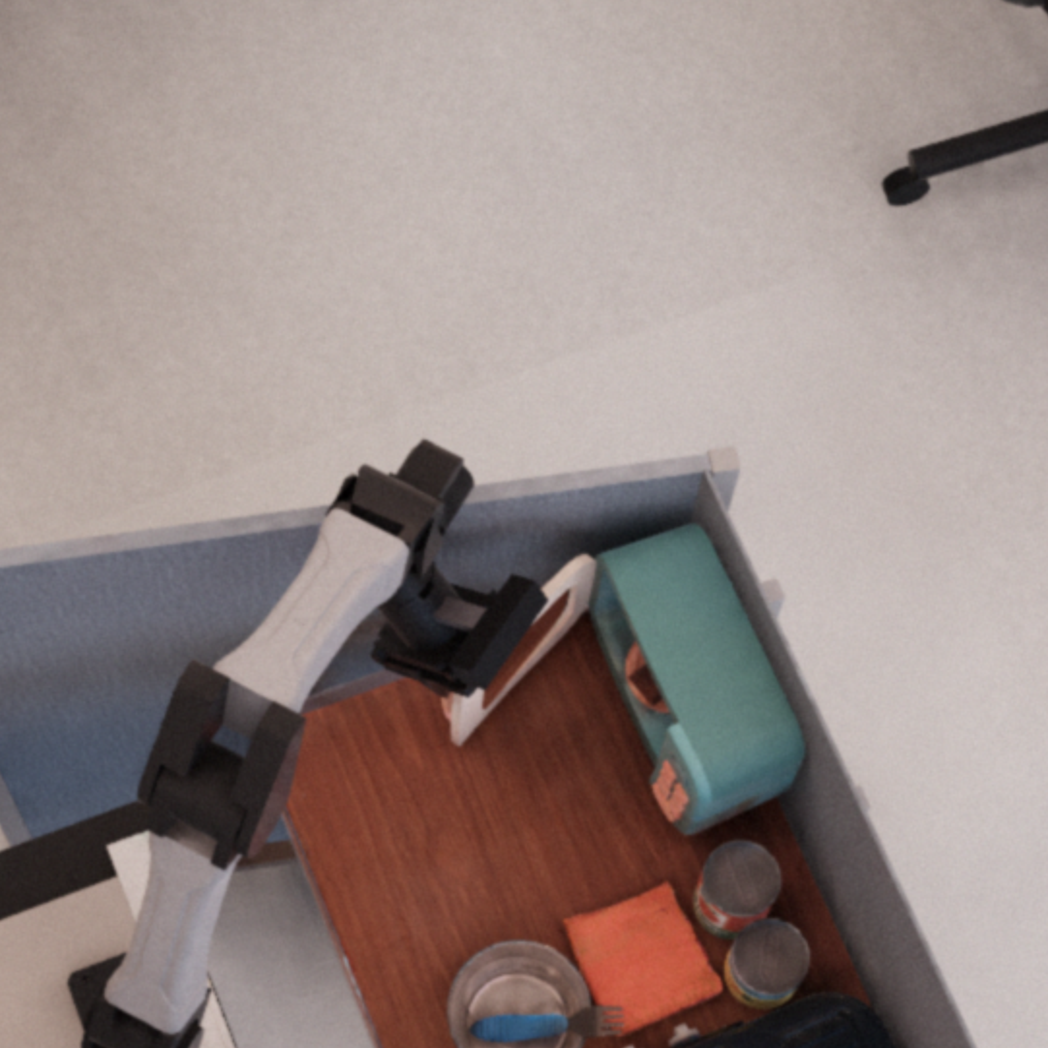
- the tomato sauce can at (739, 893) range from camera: 2.15 m
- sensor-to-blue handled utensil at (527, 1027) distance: 2.15 m
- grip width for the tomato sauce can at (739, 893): 0.06 m
